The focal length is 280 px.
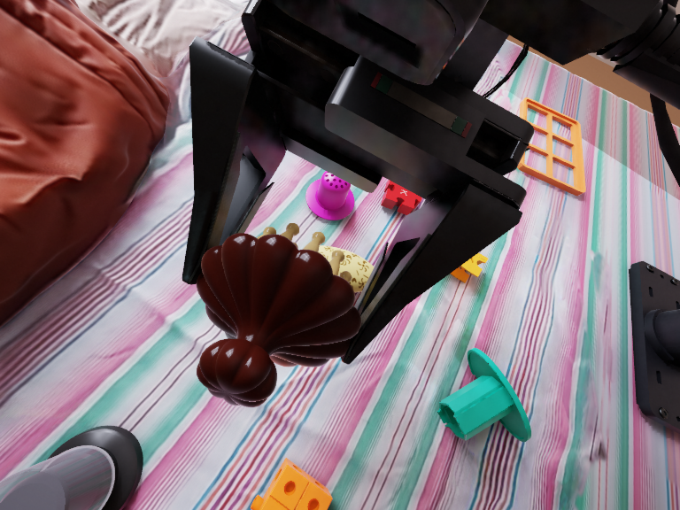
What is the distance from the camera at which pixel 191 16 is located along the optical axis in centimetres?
35.8

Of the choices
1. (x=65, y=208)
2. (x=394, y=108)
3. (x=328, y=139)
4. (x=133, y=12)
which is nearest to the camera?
(x=394, y=108)

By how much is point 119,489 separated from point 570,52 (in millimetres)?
297

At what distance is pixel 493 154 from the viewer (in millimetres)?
93

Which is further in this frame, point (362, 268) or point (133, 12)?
point (133, 12)

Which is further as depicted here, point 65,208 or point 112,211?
point 112,211

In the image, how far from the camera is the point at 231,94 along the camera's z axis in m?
0.085

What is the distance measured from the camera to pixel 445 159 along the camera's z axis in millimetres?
85

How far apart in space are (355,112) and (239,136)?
38mm

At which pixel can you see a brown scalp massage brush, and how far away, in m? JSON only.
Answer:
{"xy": [256, 304], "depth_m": 0.092}

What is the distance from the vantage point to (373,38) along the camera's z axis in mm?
56

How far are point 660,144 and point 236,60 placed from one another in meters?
0.163

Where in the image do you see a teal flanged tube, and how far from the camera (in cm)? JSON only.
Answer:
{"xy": [491, 387], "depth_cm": 24.1}

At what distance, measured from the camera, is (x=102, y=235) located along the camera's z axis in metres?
0.245

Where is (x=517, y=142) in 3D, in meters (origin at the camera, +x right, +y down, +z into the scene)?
(0.057, -0.036, 0.089)

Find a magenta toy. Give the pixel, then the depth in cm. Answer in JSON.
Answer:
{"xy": [328, 203], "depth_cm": 30.1}

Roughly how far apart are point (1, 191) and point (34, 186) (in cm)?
1.7

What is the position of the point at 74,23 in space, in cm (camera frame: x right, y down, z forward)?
(-23.7, -20.7, 24.7)

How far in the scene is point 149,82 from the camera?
29.8 centimetres

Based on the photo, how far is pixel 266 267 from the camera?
0.088 m
